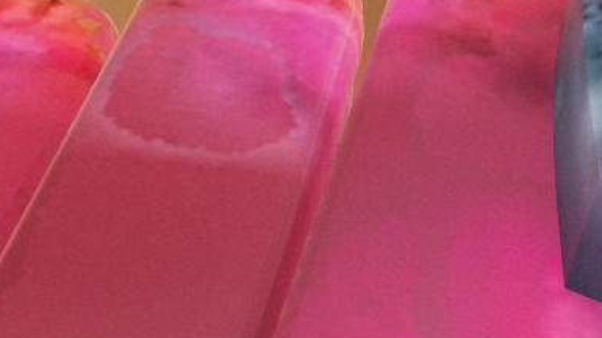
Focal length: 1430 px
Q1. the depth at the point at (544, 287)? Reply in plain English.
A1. The point at (544, 287) sits about 8.3 in away.

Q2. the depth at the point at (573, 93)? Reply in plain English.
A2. The point at (573, 93) sits about 8.7 in away.

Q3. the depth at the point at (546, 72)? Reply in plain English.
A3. The point at (546, 72) sits about 10.0 in away.

